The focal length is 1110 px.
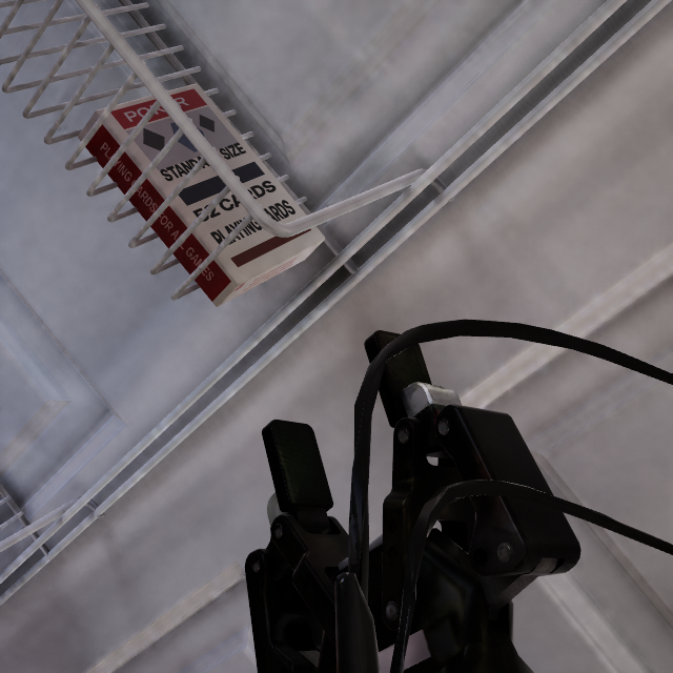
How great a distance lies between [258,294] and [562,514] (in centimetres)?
24.4

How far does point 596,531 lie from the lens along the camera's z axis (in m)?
0.52

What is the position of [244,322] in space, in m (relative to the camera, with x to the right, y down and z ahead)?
(-0.047, -0.007, 0.566)

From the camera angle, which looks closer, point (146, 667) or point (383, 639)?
point (383, 639)

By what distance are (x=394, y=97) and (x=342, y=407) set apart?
6.18 inches

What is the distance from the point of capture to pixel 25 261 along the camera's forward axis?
632 mm

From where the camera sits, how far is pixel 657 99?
423 mm

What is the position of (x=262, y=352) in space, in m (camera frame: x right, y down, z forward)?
(-0.038, 0.008, 0.568)

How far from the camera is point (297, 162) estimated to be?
0.53 m

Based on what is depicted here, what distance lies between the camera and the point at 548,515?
347 millimetres

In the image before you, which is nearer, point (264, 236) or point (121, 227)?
point (264, 236)

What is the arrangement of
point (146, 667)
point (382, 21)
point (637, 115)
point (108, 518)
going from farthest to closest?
1. point (146, 667)
2. point (108, 518)
3. point (382, 21)
4. point (637, 115)

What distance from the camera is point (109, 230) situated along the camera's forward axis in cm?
59.0

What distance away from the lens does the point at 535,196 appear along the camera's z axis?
46.2 centimetres

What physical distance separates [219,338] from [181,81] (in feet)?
0.43

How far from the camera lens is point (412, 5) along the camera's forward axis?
1.524 feet

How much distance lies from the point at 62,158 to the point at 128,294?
0.08 m

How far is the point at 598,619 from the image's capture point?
530 millimetres

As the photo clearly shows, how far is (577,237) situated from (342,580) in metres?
0.25

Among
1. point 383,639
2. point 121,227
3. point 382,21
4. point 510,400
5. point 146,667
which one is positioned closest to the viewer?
point 383,639

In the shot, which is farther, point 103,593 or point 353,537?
point 103,593

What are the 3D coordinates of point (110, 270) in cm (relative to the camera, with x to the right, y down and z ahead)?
(-12.2, -3.5, 60.1)

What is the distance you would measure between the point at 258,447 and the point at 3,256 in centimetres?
18.8
